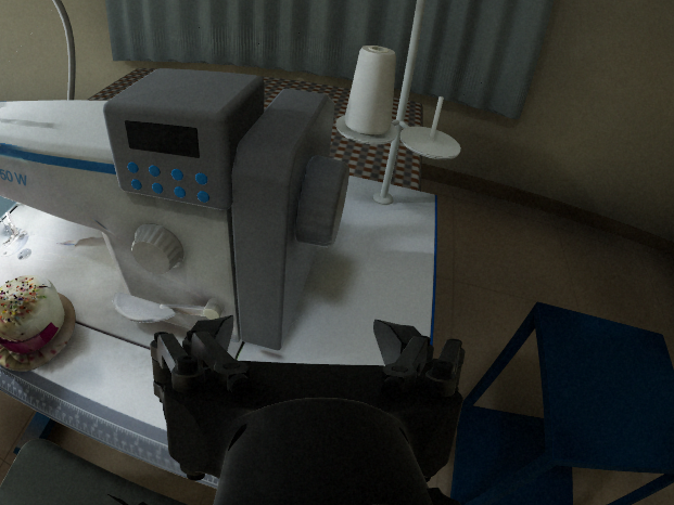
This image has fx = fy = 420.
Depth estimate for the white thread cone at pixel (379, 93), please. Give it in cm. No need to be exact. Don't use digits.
Forty-seven centimetres.
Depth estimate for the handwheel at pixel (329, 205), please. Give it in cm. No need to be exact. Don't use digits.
Thirty-two centimetres.
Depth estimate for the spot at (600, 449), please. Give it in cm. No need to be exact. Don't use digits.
Fifty-eight centimetres.
